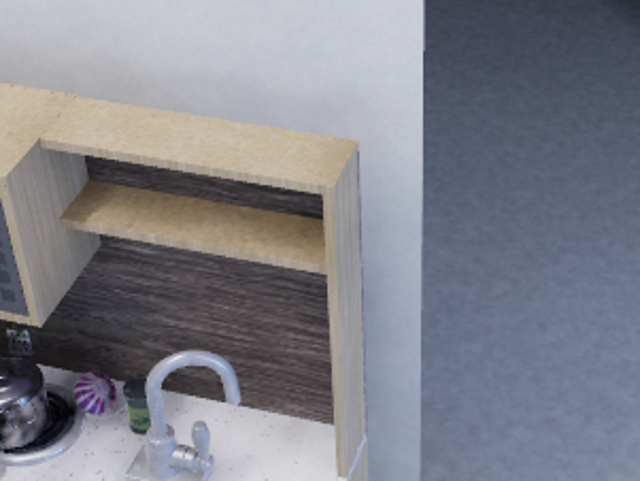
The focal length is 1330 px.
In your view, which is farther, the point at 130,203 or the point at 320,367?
the point at 320,367

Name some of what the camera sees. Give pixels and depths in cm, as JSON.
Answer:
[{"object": "silver cookware", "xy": [7, 392], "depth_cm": 158.8}, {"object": "tap spout", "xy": [224, 369], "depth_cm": 150.0}, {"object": "silver pot", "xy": [35, 418], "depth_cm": 157.9}]

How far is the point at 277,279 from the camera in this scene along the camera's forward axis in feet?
5.02

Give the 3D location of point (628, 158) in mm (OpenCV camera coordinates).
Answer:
(728, -194, 3117)

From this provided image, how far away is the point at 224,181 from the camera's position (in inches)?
57.70

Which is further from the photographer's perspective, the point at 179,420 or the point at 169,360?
the point at 179,420

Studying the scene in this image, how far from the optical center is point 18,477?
160.9 cm

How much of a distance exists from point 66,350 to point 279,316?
326 mm

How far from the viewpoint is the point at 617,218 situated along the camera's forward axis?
2939 millimetres

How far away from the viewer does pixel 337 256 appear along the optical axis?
1.37 metres

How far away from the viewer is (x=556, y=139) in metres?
3.19

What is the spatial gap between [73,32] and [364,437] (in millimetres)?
593

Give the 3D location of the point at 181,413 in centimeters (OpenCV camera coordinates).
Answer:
(-17.4, 21.8, 168.0)

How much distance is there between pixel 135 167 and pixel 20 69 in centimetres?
21.9

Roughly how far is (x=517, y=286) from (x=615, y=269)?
21.9 cm

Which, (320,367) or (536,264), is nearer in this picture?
(320,367)

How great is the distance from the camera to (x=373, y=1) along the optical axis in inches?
54.61

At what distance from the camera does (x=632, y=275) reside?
2783 millimetres
